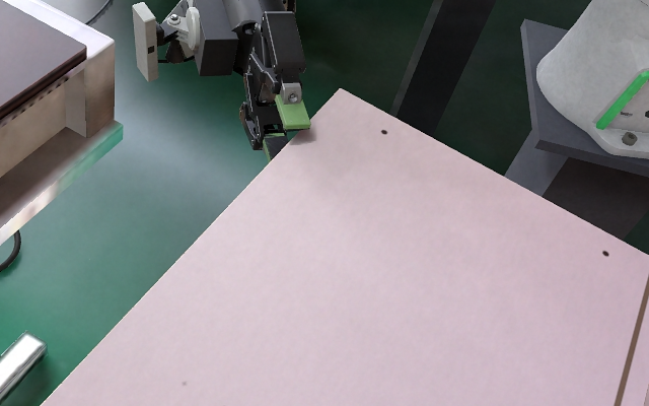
Measured from the camera, pixel (629, 152) is 2 ft away.
The distance between the lens and pixel (489, 139) is 7 ft.
The scene depth at pixel (146, 261) is 5 ft.
The segment joining pixel (629, 152) and pixel (495, 151) has a length of 5 ft.
For pixel (363, 395) versus pixel (495, 151), the deeper object is pixel (495, 151).
Of pixel (486, 91) and pixel (114, 374), the more distant from the viewpoint is pixel (486, 91).
The straight-line distance between pixel (114, 374) and pixel (146, 261) is 4 ft.
